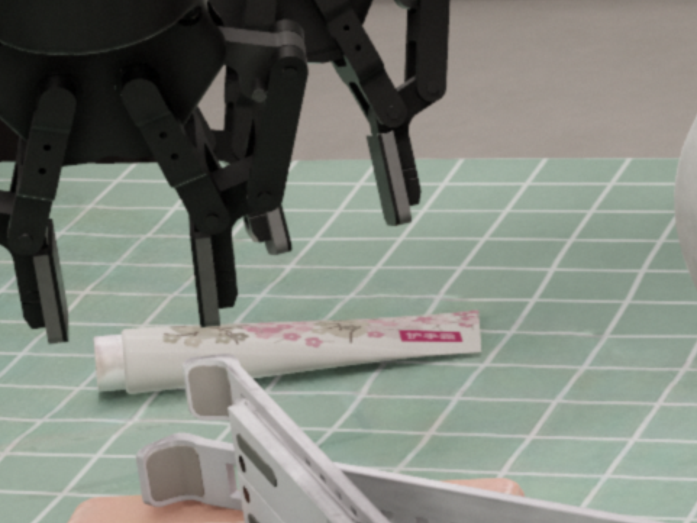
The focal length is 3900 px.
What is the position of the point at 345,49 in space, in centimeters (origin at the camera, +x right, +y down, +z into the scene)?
(-0.1, -8.4, 155.1)

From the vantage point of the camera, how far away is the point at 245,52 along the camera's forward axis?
1.251 metres

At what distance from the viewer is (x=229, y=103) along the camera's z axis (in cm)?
156.5

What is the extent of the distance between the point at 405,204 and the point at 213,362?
0.430ft

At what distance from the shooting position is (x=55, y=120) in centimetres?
124.2

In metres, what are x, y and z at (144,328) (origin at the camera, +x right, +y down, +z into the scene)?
(-0.096, 0.031, 1.838)

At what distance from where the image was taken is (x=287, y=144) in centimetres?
126.2

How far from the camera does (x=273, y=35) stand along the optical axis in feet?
4.123

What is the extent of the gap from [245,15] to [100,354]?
1.075ft

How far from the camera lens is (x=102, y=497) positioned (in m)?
1.675

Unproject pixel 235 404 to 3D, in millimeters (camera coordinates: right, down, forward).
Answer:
(-46, 59, 1602)

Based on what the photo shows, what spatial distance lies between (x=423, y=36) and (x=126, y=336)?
32.4 cm

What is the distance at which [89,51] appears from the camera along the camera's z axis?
1210 mm

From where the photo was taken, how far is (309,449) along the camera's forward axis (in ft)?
5.098

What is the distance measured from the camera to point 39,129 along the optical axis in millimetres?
1246
